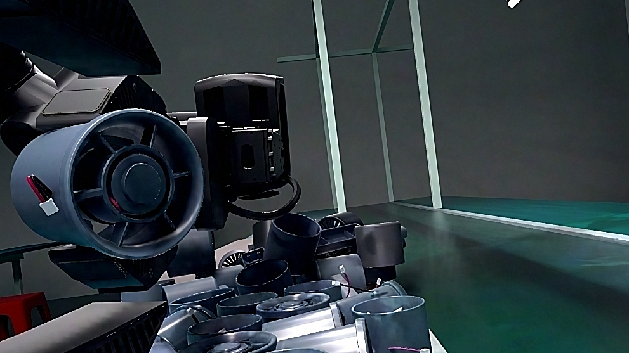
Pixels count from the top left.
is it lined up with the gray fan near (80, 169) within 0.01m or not No
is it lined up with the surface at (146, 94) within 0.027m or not No
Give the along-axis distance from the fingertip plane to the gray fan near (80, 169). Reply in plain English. Something like 0.014m.
